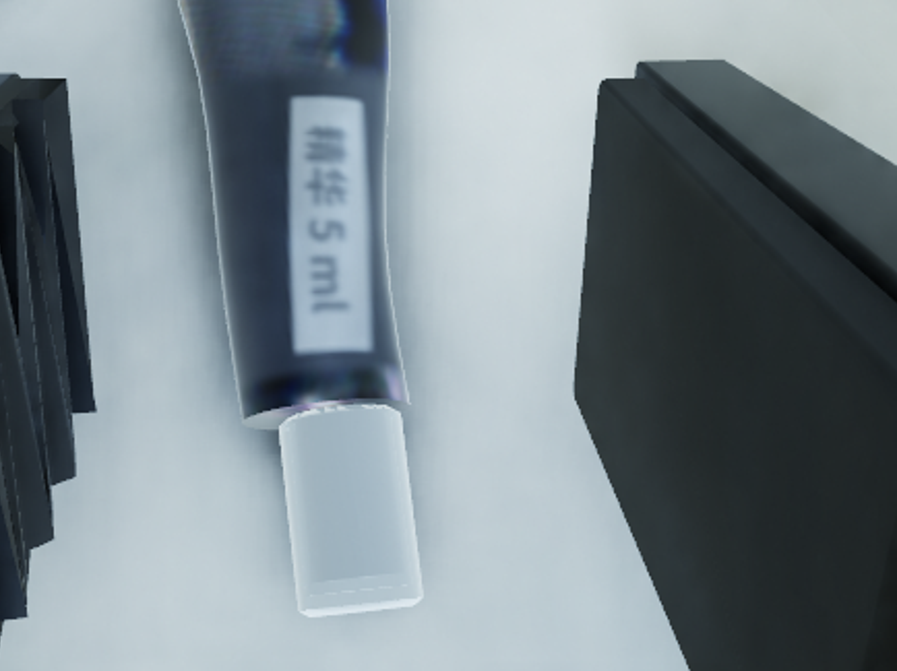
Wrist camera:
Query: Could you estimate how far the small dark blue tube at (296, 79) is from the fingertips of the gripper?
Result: The fingertips are 0.041 metres from the small dark blue tube at (296, 79).
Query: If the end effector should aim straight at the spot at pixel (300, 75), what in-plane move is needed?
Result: About 0.003 metres to the left and 0.003 metres up.
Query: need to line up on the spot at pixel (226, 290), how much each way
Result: Move 0.011 metres to the left and 0.016 metres down to align with the spot at pixel (226, 290).
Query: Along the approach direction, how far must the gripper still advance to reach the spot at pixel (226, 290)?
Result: 0.026 metres from the fingertips.
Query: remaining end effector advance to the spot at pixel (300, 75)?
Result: Roughly 0.042 metres.
